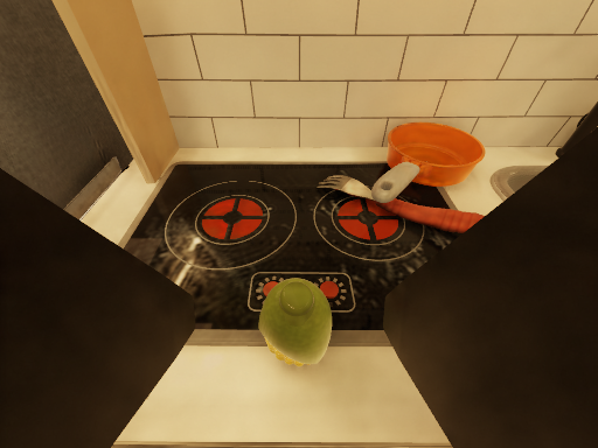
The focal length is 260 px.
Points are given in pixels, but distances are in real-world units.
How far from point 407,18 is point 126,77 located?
0.797 feet

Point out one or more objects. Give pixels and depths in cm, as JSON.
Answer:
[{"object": "fork", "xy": [445, 216], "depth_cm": 19.4}, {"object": "orange pan", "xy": [447, 155], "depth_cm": 28.4}]

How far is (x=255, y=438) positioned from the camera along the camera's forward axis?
0.118 m

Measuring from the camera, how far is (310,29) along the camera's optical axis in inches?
9.10

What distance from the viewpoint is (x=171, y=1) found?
0.218m

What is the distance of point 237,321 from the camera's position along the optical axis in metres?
0.153

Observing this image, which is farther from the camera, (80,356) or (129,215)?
(129,215)

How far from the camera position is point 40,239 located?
0.118 ft

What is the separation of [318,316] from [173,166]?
23.8cm

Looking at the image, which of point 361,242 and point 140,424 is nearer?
point 140,424

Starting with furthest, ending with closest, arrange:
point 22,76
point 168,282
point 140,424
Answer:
point 22,76
point 140,424
point 168,282

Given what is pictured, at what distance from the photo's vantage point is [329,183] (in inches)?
9.39

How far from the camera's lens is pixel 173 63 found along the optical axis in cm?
25.0

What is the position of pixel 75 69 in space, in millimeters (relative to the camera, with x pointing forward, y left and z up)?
(384, 331, 229)

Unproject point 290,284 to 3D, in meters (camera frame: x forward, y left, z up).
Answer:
(0.113, 0.004, -0.026)

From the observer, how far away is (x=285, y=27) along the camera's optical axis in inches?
9.05

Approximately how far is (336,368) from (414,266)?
87 mm

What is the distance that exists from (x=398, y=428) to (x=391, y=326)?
0.080 meters
